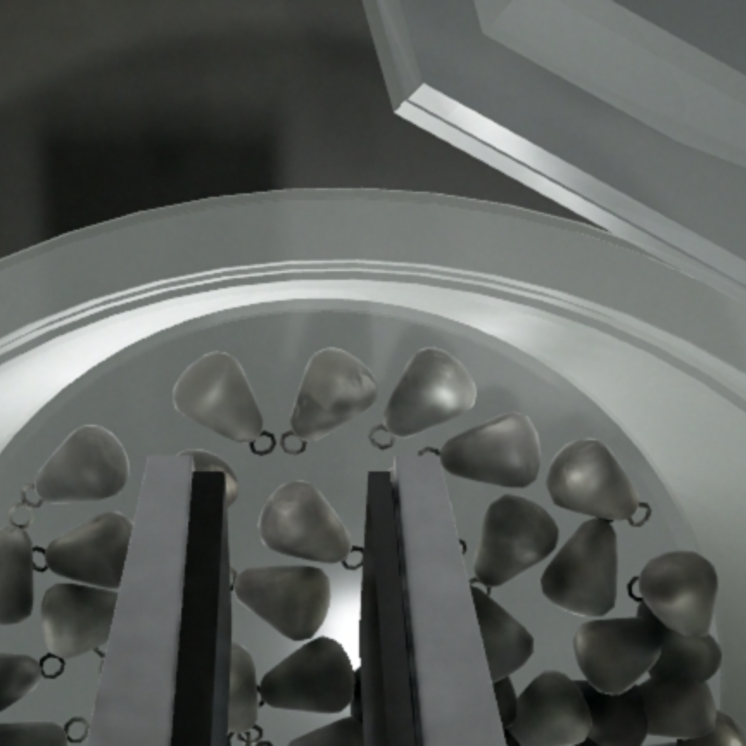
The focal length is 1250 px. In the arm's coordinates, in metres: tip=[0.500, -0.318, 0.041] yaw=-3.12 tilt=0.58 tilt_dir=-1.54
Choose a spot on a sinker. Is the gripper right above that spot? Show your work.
Sinker: pixel (294, 505)
Going straight down, the gripper lands at: (293, 499)
Error right in the picture ≈ 0.000 m
Error up in the picture ≈ -0.001 m
Picture right, in the arm's axes = (cos(yaw), sin(yaw)) = (cos(-3.12), sin(-3.12)) = (-1.000, -0.022)
Picture up, in the arm's axes = (-sin(yaw), cos(yaw)) = (0.022, -1.000)
Move = error right × picture right + error up × picture up = 0.000 × (-1.000, -0.022) + (-0.001) × (0.022, -1.000) = (0.000, 0.001) m
Target = tip + move = (0.500, -0.318) + (0.000, 0.001) = (0.500, -0.317) m
Length of the move = √(0.000² + 0.001²) = 0.001 m
Lined up (within 0.02 m)? 0.001 < 0.02, so yes
